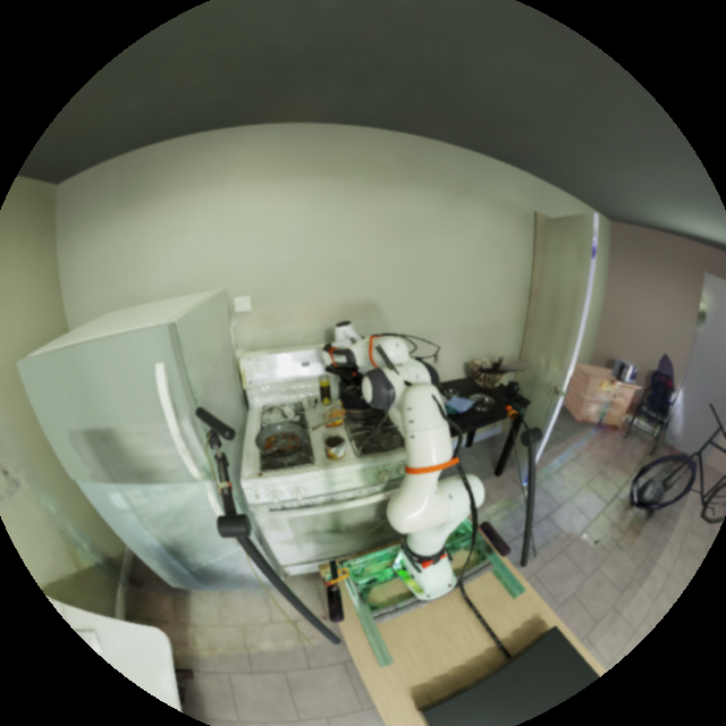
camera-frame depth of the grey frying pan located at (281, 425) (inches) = 43.2
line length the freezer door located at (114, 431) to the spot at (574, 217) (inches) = 96.2
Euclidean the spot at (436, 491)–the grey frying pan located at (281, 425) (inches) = 29.5
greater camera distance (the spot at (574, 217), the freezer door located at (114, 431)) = spot at (574, 217)
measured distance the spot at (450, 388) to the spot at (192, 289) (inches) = 69.3
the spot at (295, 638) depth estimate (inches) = 33.8
